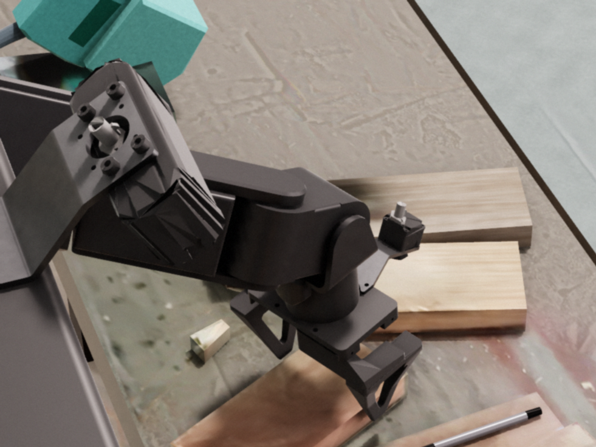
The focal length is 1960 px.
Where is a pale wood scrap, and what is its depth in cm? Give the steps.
Location: (206, 337)
Edges: (194, 352), (225, 322)
Apparent span = √((225 − 194)² + (352 − 322)²) = 43 px
Real span ≈ 3.5 cm
Distance = focal length × real span ÷ apparent span = 1960 × 3.5 ÷ 43 = 159.5 cm
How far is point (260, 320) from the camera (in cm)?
153.4
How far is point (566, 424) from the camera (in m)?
1.55
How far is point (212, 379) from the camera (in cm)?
158.7
